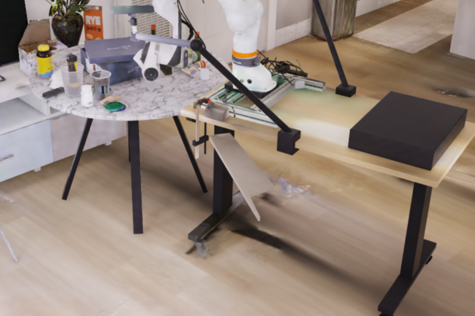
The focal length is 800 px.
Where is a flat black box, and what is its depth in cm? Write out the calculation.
Position in the image: (404, 125)
Edges: (361, 118), (453, 141)
Size in pixels = sqrt((453 - 361)^2 + (141 - 118)^2) = 95 px
Actual size: about 39.7 cm
Distance = focal length * actual size / size in pixels = 800 * 39.7 / 95 = 334.3 cm
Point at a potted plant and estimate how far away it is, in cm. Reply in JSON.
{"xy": [61, 26], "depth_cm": 455.3}
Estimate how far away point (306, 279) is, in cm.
385.8
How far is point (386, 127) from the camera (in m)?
3.335
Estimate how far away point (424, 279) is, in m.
3.875
